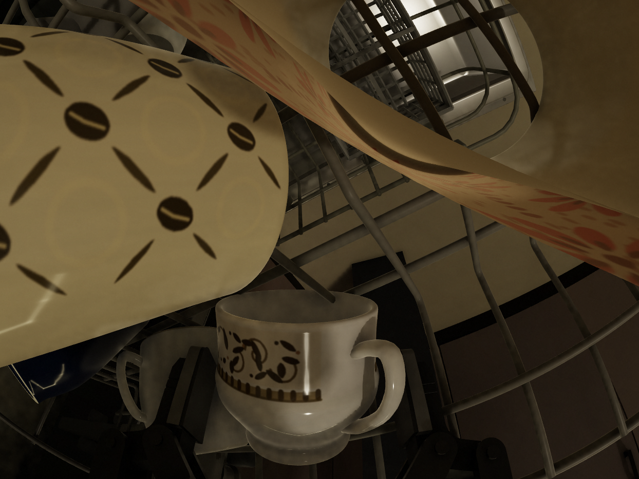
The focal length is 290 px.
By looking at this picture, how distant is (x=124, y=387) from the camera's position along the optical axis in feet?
0.363

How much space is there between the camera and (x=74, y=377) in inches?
3.20

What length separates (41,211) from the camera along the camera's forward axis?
0.091 feet

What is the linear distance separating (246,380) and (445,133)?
10.1 cm

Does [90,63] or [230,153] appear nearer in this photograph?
[90,63]

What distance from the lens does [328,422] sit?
3.28 inches

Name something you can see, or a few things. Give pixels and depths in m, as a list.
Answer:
- white cup (299, 400): 0.082 m
- cutlery basket (359, 56): 0.243 m

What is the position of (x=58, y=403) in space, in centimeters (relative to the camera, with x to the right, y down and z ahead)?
(-63.3, 39.7, 42.9)

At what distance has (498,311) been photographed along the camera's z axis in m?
0.122

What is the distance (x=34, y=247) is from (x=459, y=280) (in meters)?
0.919

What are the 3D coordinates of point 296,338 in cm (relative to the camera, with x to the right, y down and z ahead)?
(-0.7, 2.9, 8.3)

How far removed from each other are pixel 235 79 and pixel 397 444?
50.5cm

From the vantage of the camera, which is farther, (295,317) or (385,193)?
(385,193)

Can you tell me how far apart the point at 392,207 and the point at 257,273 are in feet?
2.082

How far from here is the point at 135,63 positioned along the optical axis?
0.136 feet

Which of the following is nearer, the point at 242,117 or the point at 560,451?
the point at 242,117

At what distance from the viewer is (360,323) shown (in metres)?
0.092

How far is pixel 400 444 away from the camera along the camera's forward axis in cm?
9.0
